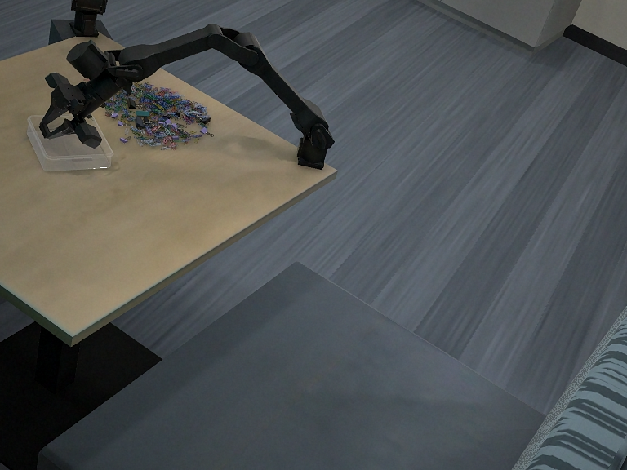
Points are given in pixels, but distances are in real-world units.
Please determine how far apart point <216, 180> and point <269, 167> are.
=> Approximately 0.16 m.
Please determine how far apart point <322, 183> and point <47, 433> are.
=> Approximately 0.94 m.
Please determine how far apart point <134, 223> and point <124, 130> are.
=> Approximately 0.36 m.
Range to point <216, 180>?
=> Approximately 2.21 m.
